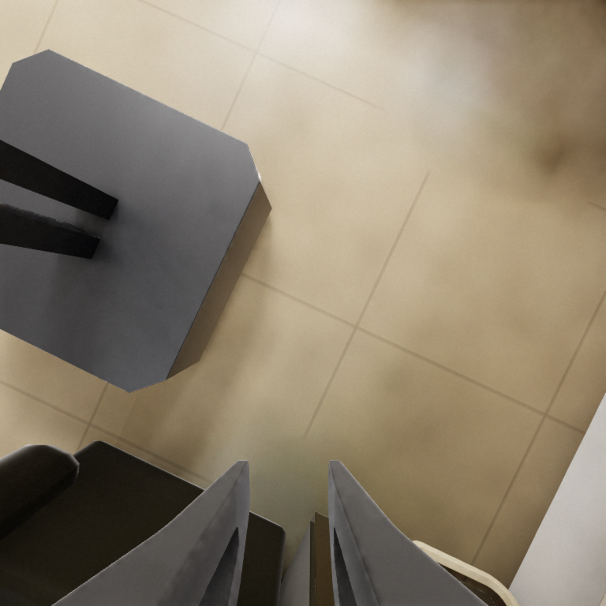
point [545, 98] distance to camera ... 89.8 cm
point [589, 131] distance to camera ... 89.7 cm
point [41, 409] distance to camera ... 95.2 cm
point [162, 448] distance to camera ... 94.5 cm
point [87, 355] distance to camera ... 70.1 cm
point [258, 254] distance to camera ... 92.7 cm
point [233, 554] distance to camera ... 6.9 cm
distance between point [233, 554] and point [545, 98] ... 125.9 cm
